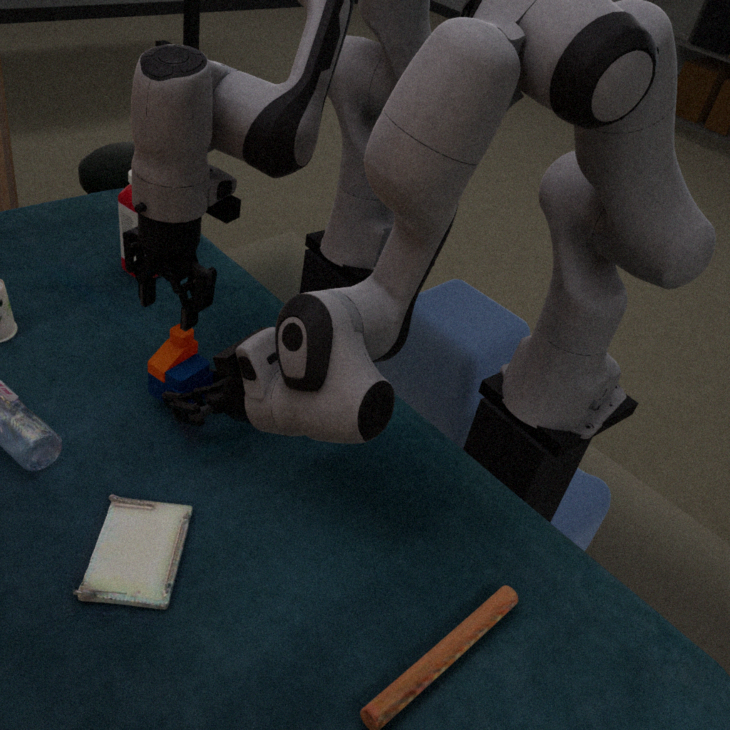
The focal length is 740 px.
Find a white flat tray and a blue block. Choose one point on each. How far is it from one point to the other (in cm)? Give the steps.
White flat tray: at (146, 539), depth ≈ 88.3 cm
Blue block: at (189, 372), depth ≈ 101.4 cm
Difference across the image ≈ 19.8 cm
Depth difference = 101.4 - 88.3 = 13.1 cm
Distance = √(difference across the image² + depth difference²) = √(19.8² + 13.1²) = 23.7 cm
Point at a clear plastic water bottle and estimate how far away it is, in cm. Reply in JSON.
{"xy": [35, 434], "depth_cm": 91.6}
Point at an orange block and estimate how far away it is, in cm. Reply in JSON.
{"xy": [165, 360], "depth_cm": 101.4}
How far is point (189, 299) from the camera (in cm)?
95.3
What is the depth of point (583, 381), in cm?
109.8
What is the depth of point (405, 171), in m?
0.71
